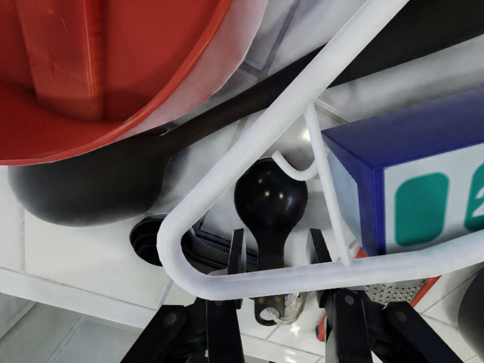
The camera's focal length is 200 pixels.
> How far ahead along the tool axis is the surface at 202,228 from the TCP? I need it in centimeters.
1.5 cm or so.
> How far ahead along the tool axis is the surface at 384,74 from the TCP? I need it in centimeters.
2.6 cm or so.
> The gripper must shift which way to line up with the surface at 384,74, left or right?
right
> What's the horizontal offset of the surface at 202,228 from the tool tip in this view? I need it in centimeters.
Maybe 5.2 cm to the left.
